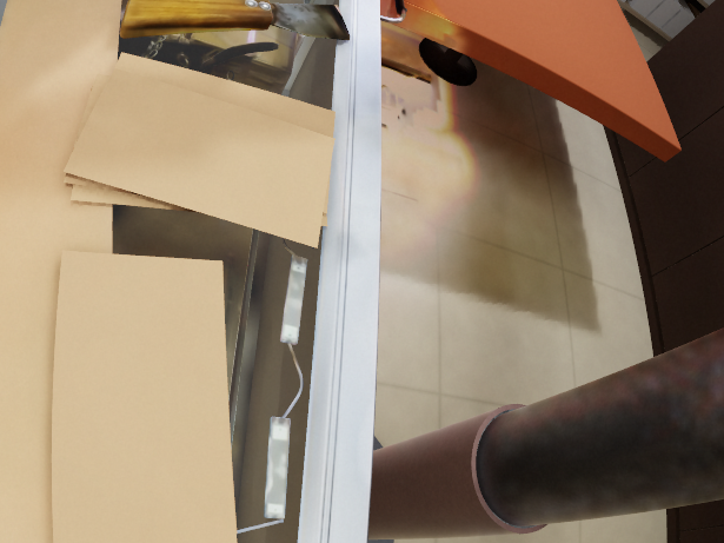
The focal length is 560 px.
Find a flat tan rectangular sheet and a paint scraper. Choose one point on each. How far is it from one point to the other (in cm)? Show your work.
Flat tan rectangular sheet: pixel (159, 353), depth ≈ 33.9 cm
Paint scraper: pixel (163, 20), depth ≈ 41.5 cm
Difference in the image plane ≈ 27.6 cm
Depth difference = 41.5 - 33.9 = 7.6 cm
Total distance = sqrt(difference in the image plane^2 + depth difference^2) = sqrt(27.6^2 + 7.6^2) = 28.6 cm
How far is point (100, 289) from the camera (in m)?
0.339
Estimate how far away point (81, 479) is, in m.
0.297
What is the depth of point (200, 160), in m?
0.393
